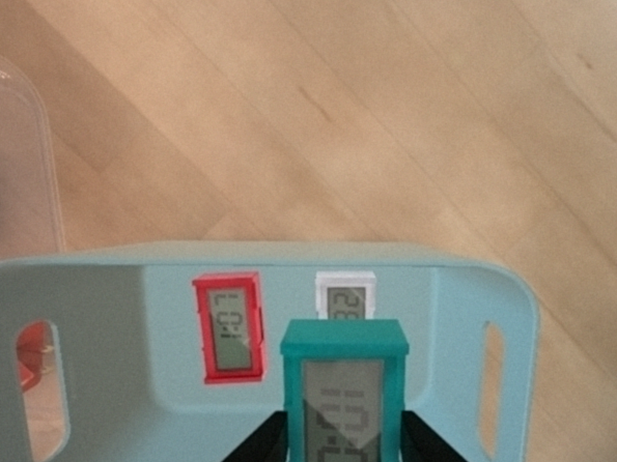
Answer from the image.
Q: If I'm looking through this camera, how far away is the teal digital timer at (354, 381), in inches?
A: 3.3 in.
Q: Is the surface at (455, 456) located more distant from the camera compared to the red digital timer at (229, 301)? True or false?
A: False.
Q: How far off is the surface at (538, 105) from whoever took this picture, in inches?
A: 6.8 in.
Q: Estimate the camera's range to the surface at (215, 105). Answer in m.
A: 0.190 m.
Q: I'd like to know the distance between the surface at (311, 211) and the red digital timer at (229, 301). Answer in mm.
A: 69 mm.
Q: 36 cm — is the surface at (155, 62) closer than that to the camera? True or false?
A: True.
